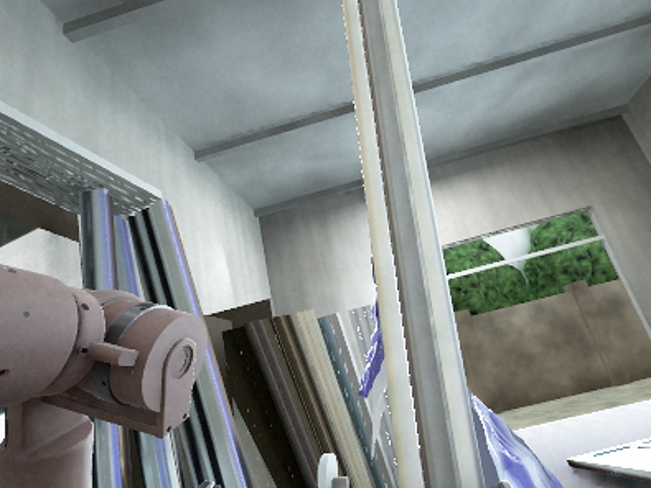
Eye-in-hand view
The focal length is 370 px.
How far back from the lens is the spot at pixel (43, 459)? In centimeters, please.

It's 35.6 centimeters away.

Find the distance between the spot at pixel (15, 136) and the camera. In centimeters, please.

112.0 centimeters.

Depth reading at the spot at pixel (43, 203)? In centimeters, please.

149.4 centimeters from the camera.

Determine whether the spot at pixel (98, 312) is positioned farther from the camera than the spot at pixel (378, 53).

yes

How far does the spot at pixel (389, 287) lie from the point of view of this shot? In centimeters, please.

I'd estimate 16.1 centimeters.

